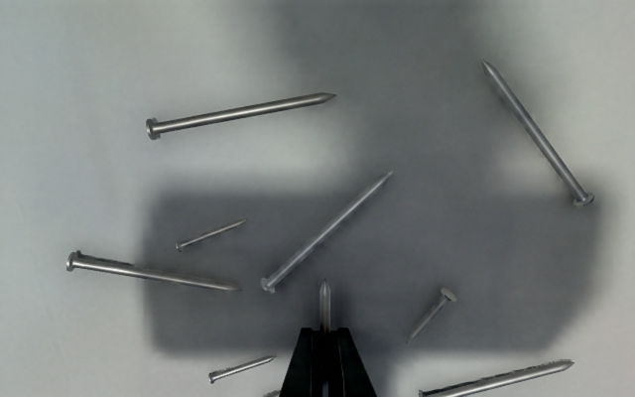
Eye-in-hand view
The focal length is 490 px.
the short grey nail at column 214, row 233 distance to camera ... 16.1 cm.
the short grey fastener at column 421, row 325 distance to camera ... 17.2 cm.
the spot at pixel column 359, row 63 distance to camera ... 14.6 cm.
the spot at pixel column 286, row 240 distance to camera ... 16.5 cm.
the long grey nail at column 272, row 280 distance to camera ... 16.4 cm.
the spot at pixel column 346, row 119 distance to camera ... 15.2 cm.
